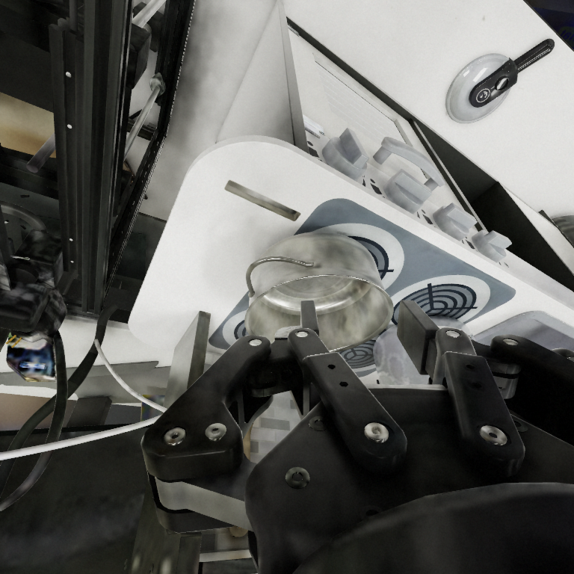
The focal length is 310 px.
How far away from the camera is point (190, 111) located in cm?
66.5

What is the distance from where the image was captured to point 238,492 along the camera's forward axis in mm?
71

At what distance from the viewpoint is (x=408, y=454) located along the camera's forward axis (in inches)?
2.85

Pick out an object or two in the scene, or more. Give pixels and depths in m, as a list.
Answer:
- lid (471,97): 0.645 m

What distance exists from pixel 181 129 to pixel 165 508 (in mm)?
762

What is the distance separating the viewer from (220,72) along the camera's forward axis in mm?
611

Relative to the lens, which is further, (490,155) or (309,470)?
(490,155)

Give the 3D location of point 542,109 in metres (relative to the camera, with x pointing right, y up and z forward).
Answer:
(0.567, 0.394, 0.695)

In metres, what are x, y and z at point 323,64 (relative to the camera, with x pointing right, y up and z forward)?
(0.058, 0.354, 0.499)

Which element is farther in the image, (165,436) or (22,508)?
(22,508)

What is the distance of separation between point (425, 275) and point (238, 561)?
268 mm

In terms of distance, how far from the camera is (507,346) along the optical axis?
0.11 meters

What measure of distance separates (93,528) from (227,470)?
551 mm

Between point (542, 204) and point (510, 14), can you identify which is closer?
point (510, 14)

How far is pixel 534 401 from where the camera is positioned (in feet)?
0.37

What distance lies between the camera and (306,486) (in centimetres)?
6.5

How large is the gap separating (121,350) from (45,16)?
40.2 cm

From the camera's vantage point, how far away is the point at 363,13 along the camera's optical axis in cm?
55.1
